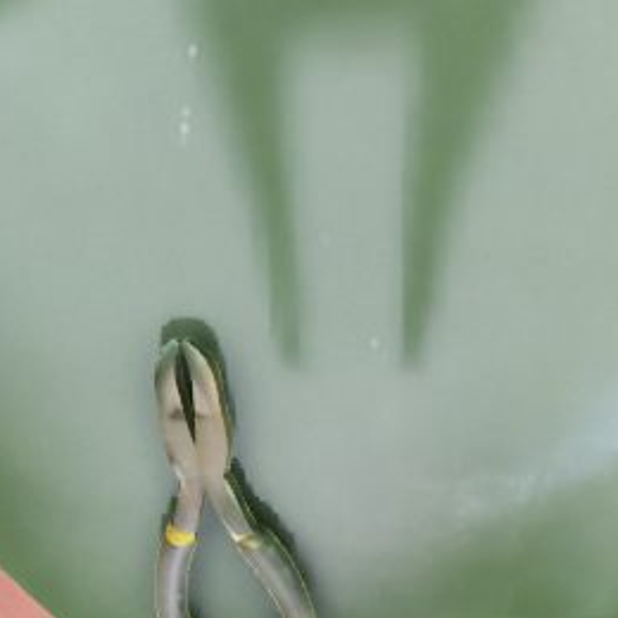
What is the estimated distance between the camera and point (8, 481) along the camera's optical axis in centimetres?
15.9

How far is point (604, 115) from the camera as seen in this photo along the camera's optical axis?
0.11m

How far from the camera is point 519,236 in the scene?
0.12 metres

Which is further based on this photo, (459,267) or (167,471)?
(167,471)

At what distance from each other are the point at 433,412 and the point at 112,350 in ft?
0.25

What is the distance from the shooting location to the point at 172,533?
0.15 meters

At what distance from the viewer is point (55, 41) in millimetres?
122

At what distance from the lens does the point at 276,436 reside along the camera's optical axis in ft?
0.47

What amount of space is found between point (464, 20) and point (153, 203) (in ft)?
0.24

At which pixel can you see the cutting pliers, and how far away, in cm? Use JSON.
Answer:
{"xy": [193, 445], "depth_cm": 13.9}

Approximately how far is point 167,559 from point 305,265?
3.30 inches

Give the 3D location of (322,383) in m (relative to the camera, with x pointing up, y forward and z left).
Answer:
(-0.017, 0.137, -0.003)

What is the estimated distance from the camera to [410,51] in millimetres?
114

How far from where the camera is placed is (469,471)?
0.456ft

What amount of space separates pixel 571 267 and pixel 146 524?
0.409 ft

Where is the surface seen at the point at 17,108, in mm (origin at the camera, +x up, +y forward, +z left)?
(46, 127, 68)
